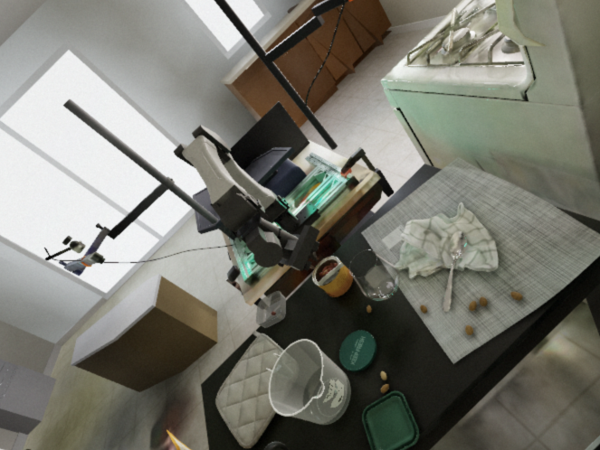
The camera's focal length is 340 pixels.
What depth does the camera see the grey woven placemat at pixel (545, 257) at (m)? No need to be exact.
Close to 0.59 metres.
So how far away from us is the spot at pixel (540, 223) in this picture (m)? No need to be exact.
Somewhere near 0.63 metres.
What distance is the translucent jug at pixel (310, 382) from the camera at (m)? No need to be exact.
It's 0.72 metres away.
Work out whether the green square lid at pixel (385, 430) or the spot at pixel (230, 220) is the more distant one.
The spot at pixel (230, 220), by depth.
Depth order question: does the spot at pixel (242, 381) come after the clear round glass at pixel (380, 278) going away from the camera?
yes
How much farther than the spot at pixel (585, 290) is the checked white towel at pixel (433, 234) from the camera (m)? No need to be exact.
My estimate is 0.15 metres.
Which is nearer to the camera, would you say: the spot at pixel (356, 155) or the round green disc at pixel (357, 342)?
the round green disc at pixel (357, 342)
